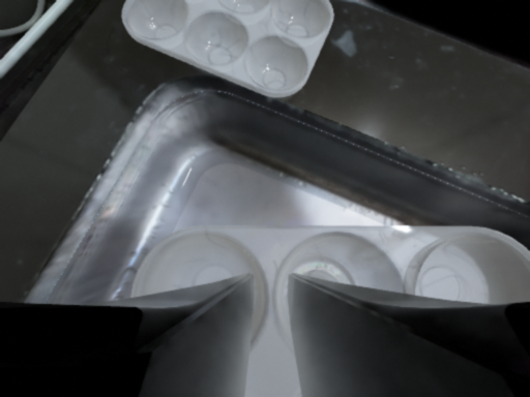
> what sideways move puts the gripper in line with the steel sink at column 145, row 155?
12 cm left
> Depth estimate for the white wire rack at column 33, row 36, please.
16 cm
> In image terms, is the white wire rack left of the end effector?
Yes
> What forward advance puts the fingertips level with the steel sink at column 145, row 155?
15 cm
